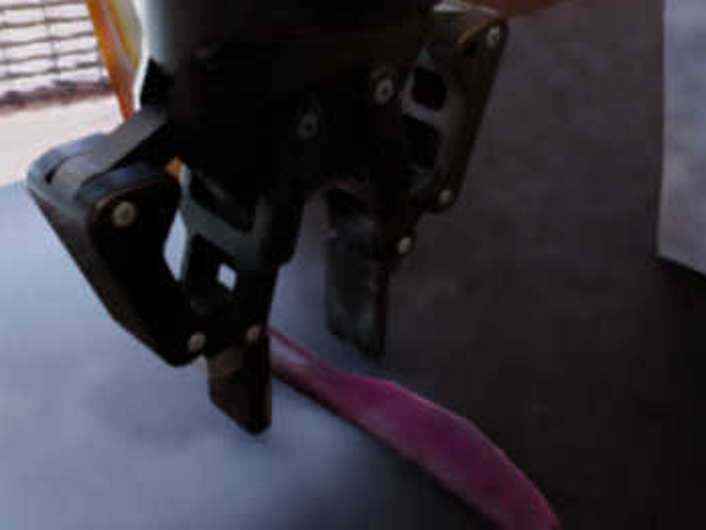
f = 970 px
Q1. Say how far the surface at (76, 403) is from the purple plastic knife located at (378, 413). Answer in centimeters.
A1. ~10 centimeters

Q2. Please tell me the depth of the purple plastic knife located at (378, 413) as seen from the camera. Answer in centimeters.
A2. ~28 centimeters

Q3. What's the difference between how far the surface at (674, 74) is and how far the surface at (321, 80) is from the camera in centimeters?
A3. ~7 centimeters

